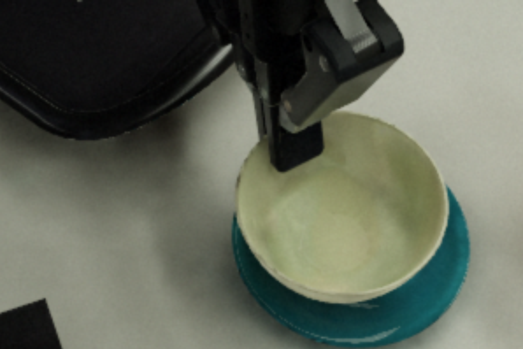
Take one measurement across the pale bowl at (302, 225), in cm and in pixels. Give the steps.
Physical size ~ 8.0 cm
Opposite edges: (247, 242), (440, 173)
Size in the image = sqrt((440 - 247)**2 + (242 - 173)**2) = 205 px
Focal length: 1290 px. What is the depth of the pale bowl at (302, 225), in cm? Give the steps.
Depth = focal length * physical size / size in the image = 1290 * 8.0 / 205 = 50.3 cm
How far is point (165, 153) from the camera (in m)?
0.56
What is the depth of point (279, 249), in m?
0.52
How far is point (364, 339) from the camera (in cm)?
51.5
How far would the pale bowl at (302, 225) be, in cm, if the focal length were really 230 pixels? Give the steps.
Depth = focal length * physical size / size in the image = 230 * 8.0 / 205 = 9.0 cm
